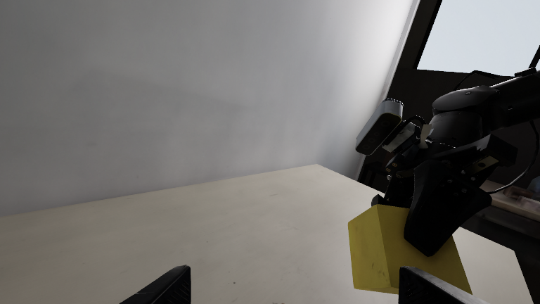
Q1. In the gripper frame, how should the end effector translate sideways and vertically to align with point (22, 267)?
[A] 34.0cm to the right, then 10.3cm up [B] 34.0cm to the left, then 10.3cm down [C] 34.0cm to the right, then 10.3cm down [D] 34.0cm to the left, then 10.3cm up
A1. B

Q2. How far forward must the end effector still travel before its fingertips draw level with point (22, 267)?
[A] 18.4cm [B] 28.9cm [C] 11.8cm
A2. A

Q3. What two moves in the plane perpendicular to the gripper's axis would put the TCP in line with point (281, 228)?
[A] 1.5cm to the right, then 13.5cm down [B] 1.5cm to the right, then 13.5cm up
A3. A

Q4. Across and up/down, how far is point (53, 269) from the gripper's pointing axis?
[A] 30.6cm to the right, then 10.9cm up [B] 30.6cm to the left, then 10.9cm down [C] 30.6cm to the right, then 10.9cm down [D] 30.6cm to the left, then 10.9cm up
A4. B

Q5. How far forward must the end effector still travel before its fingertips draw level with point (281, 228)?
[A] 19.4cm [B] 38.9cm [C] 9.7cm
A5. B

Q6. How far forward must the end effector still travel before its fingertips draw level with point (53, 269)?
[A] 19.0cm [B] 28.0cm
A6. A

